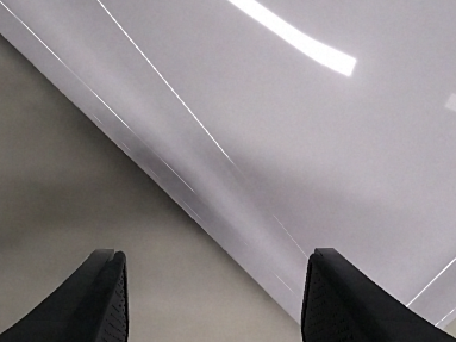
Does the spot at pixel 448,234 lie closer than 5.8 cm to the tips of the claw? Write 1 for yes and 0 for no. 0
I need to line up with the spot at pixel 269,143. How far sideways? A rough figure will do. From here, 2 cm right.
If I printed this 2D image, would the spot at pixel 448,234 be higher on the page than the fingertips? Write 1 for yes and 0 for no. 1.
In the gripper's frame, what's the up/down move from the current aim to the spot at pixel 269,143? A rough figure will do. Jog 2 cm up.
